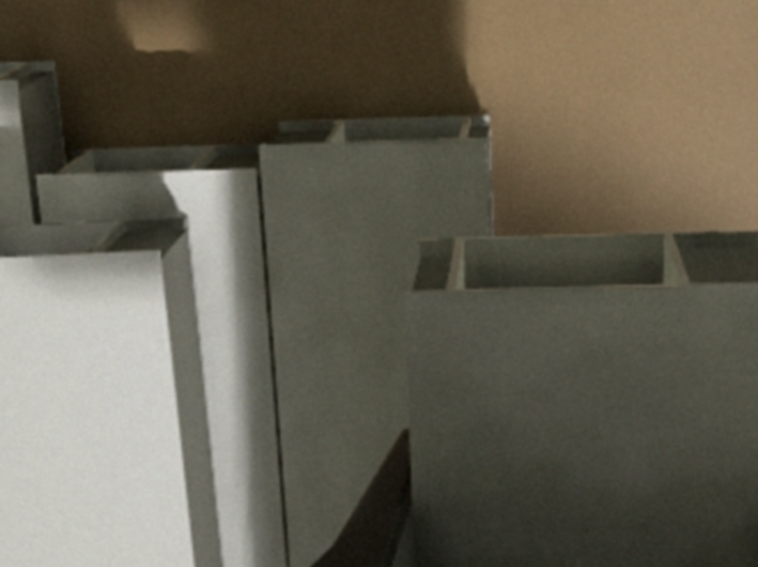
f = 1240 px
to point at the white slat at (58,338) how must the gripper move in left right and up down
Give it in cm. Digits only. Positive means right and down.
(-9.2, 0.0)
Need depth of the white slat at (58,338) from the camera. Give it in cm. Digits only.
22.0
